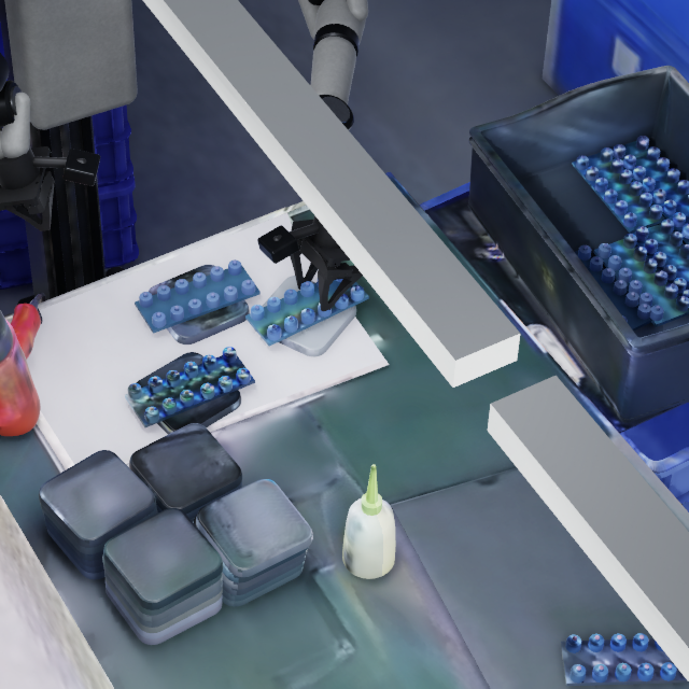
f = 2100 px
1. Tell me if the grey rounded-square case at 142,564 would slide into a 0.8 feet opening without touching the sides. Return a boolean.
True
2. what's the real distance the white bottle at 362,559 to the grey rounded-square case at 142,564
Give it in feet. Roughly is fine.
1 foot
